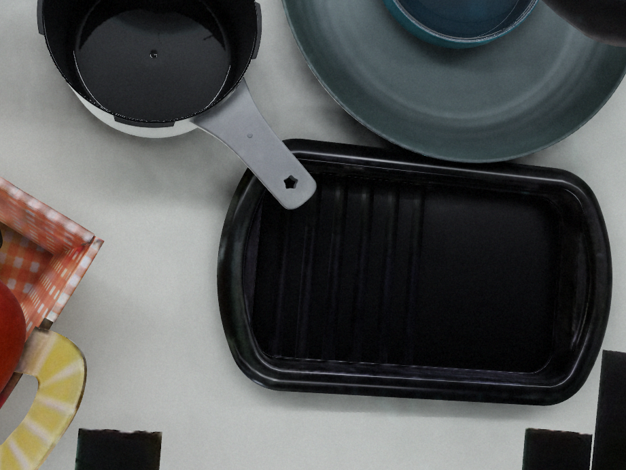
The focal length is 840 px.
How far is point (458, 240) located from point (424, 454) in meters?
0.143

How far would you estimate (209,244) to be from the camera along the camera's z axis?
53.6 cm

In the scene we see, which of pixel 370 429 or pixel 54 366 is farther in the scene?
pixel 370 429

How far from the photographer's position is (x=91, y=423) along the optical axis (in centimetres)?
52.0

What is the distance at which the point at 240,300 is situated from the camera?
506 mm

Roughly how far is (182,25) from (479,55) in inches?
7.77

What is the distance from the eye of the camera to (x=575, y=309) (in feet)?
1.813

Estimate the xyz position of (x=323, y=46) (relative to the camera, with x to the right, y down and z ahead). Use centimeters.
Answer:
(0.7, -12.1, 54.1)

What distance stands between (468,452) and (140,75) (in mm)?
325

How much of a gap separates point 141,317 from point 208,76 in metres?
0.157

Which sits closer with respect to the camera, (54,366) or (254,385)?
(54,366)

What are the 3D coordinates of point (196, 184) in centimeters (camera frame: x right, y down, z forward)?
(-7.4, -3.2, 53.6)

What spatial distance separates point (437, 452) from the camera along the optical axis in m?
0.557

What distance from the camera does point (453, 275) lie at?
560 millimetres

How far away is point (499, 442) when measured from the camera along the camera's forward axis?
565 millimetres

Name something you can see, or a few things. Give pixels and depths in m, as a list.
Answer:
- blue pan [393,8]: 0.537 m
- black baking tray [501,243]: 0.567 m
- black pot [165,64]: 0.532 m

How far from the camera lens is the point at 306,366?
1.690ft

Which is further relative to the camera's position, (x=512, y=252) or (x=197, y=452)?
(x=512, y=252)
